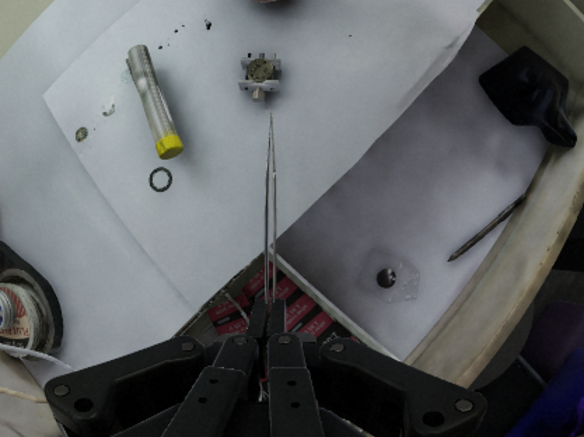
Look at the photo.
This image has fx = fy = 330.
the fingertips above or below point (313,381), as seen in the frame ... Above
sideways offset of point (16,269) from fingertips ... 19cm left
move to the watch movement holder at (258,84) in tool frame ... 1cm left, 12cm up, 6cm forward
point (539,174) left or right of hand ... Right
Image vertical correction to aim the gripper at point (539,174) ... Up
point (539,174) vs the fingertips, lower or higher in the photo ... Higher
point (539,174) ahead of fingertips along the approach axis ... 25cm
